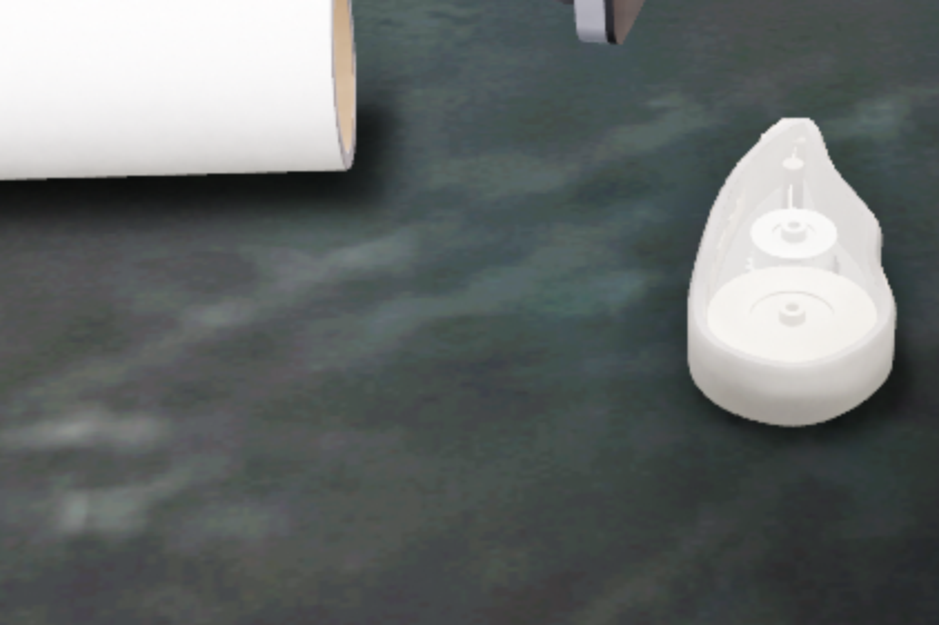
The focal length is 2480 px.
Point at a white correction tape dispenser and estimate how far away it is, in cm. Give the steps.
Position in the image: (811, 350)
Endpoints: (692, 272), (882, 272)
Span in the image = 882 - 692 = 190 px
Physical span ~ 3.7 cm
Distance = focal length * physical span / span in the image = 2480 * 3.7 / 190 = 48.3 cm
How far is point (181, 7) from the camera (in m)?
0.51
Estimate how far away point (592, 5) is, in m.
0.41
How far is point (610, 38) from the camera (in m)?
0.41
